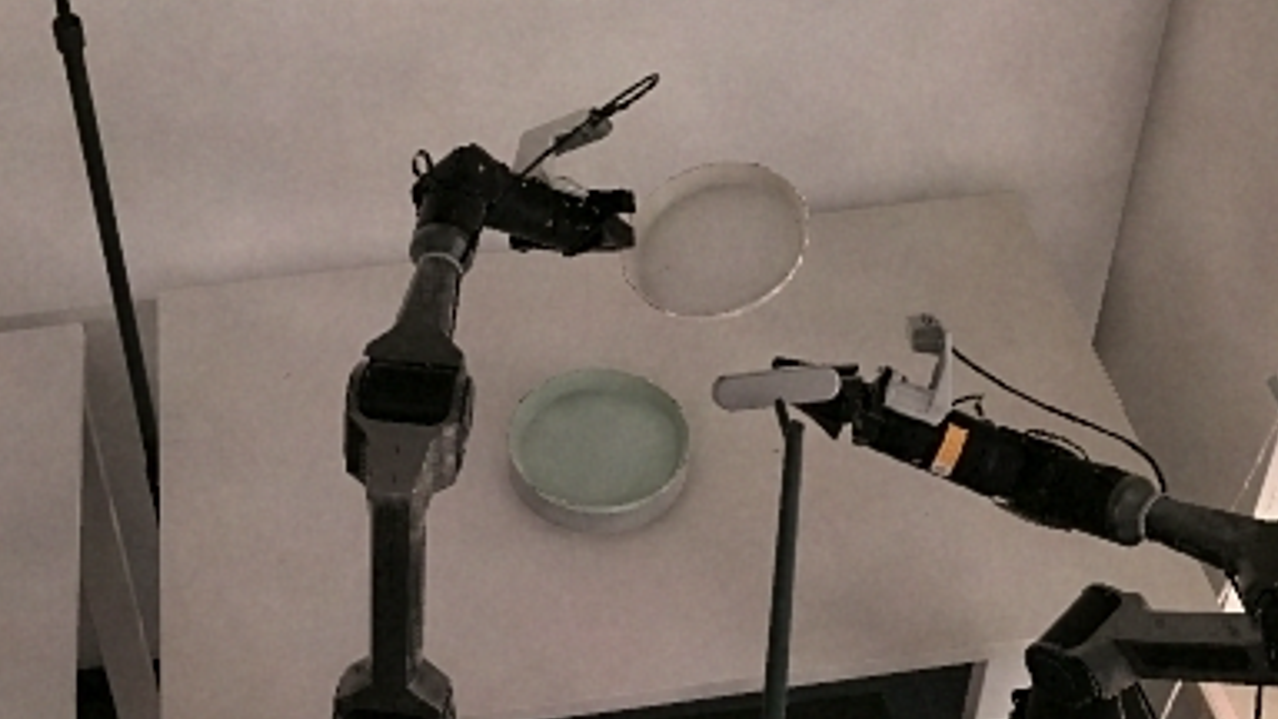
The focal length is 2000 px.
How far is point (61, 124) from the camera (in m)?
2.10
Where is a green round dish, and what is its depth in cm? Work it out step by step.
Position in the image: (600, 434)
Endpoints: (509, 441), (688, 441)
Size in pixels = 688 − 509 = 179 px
Physical size ≈ 18.2 cm
Distance = focal length × physical size / size in pixels = 2000 × 18.2 / 179 = 203.4 cm
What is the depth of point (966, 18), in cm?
216.7
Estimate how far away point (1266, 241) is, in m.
2.03
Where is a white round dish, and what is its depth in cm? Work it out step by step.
Position in the image: (730, 214)
Endpoints: (635, 241), (807, 241)
Size in pixels = 807 − 635 = 172 px
Physical size ≈ 17.1 cm
Distance = focal length × physical size / size in pixels = 2000 × 17.1 / 172 = 198.8 cm
